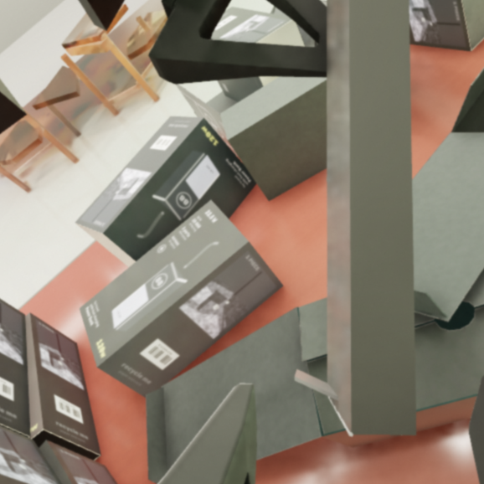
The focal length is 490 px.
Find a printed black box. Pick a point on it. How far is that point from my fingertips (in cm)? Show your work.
Where the fingertips would meet: at (363, 406), depth ≈ 8.9 cm
Printed black box: at (171, 288), depth ≈ 45.7 cm
Forward = object depth − fingertip depth = 45.7 − 8.9 = 36.8 cm
Right of the fingertips ≈ -12.9 cm
Down from the fingertips ≈ -3.6 cm
Total distance = √(forward² + right² + down²) = √(36.8² + (-12.9)² + (-3.6)²) = 39.2 cm
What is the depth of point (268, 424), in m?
0.344
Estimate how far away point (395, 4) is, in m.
0.098
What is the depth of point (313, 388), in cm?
12.2
